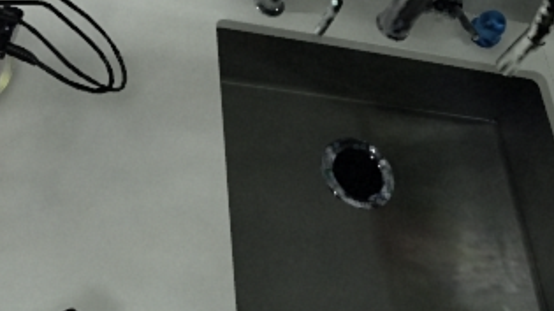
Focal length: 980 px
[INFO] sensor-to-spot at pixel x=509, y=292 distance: 1.40 m
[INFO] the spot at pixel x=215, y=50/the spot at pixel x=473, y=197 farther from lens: The spot at pixel x=473, y=197
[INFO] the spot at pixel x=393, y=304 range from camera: 1.31 m
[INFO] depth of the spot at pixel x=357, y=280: 1.31 m
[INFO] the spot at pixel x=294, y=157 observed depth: 1.37 m
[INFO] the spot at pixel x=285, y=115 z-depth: 1.40 m
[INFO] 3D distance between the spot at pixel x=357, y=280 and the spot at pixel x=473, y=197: 0.26 m
